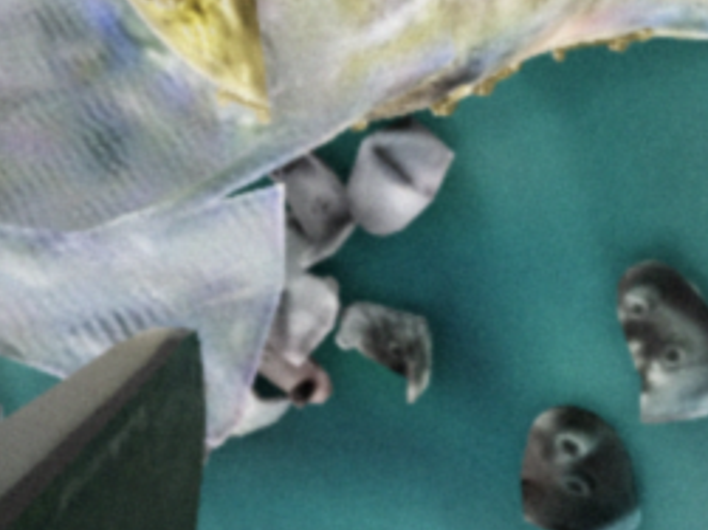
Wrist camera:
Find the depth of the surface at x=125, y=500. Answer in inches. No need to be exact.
~5 in
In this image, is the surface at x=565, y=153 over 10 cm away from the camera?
yes
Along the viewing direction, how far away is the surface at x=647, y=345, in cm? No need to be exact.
~30 cm
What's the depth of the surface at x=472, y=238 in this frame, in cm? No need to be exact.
~32 cm
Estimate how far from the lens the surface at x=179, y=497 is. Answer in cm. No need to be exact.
~14 cm
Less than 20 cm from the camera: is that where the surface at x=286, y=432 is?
no
